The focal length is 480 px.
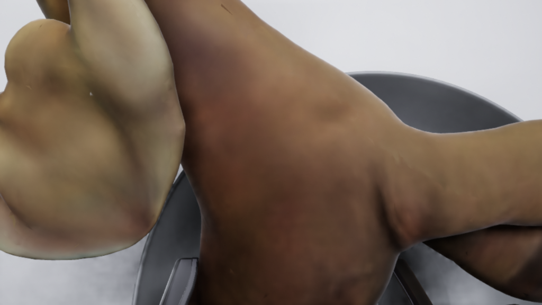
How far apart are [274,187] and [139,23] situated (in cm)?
4.5

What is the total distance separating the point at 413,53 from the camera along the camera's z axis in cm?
25.9

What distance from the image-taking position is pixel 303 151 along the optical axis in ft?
0.342

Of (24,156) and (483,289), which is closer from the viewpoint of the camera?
(24,156)

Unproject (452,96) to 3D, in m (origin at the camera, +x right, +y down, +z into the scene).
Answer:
(0.069, -0.021, 0.183)

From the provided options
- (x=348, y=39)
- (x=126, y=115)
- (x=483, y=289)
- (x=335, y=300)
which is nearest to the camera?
(x=126, y=115)

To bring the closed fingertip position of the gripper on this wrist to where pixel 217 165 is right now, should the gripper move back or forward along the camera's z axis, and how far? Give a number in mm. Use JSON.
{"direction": "back", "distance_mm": 32}

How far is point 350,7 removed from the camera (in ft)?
0.858

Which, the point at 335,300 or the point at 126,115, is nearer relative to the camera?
the point at 126,115

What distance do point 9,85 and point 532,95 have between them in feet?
0.835

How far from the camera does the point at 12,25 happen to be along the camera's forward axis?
232mm

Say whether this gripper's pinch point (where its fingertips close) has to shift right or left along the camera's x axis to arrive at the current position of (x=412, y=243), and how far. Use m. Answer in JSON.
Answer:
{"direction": "right", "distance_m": 0.026}

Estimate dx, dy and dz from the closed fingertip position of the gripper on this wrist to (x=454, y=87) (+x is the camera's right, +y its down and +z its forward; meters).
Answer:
(0.061, -0.062, 0.035)

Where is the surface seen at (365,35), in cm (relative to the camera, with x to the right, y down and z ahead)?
(5.0, -6.2, 25.8)

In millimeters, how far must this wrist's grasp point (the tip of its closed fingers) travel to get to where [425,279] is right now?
99

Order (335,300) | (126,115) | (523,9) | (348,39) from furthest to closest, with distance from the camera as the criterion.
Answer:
(523,9)
(348,39)
(335,300)
(126,115)

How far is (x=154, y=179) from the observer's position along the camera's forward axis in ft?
0.314

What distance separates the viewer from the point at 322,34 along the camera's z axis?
0.254 m

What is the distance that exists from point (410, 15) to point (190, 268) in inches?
7.84

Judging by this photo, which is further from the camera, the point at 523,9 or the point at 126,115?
the point at 523,9

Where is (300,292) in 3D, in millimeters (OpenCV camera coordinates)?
(7, 32, 111)

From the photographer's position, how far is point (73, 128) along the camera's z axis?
0.319ft

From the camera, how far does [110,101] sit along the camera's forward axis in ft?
0.293

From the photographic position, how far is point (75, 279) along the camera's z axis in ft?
0.664

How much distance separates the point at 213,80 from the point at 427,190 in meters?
0.052

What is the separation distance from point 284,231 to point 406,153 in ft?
0.104
